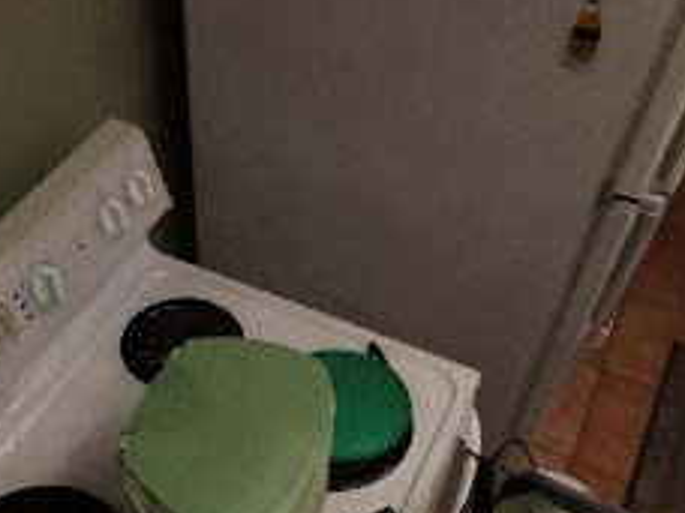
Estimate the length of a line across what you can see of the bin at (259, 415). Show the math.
Actual span ≈ 21.8 cm
Edge pixels: (144, 393), (314, 478)
Span in the image = √((314 − 144)² + (478 − 393)²) = 190 px
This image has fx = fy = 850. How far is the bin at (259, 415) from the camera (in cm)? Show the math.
Distance = focal length × actual span ÷ span in the image = 850 × 21.8 ÷ 190 = 97.5 cm
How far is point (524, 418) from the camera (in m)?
1.630
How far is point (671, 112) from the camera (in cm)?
110.1
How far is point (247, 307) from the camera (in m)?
1.374
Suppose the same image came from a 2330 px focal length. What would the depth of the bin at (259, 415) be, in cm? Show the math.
Distance = focal length × actual span ÷ span in the image = 2330 × 21.8 ÷ 190 = 267.3 cm
